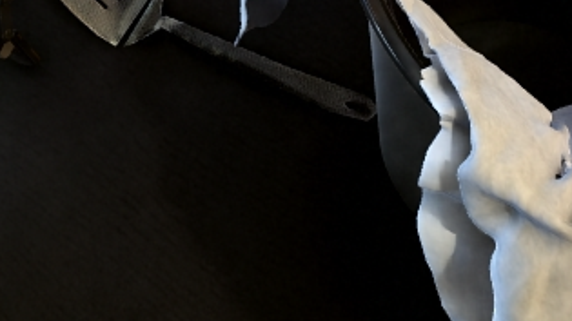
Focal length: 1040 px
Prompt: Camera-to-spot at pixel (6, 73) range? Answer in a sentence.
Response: The distance between the lens and the spot at pixel (6, 73) is 26.7 in.

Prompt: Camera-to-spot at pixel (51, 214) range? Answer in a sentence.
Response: The distance between the lens and the spot at pixel (51, 214) is 25.5 in.

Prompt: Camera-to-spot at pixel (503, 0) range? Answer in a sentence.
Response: The distance between the lens and the spot at pixel (503, 0) is 27.2 in.

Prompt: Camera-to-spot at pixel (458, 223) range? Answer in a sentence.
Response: The distance between the lens and the spot at pixel (458, 223) is 16.2 in.

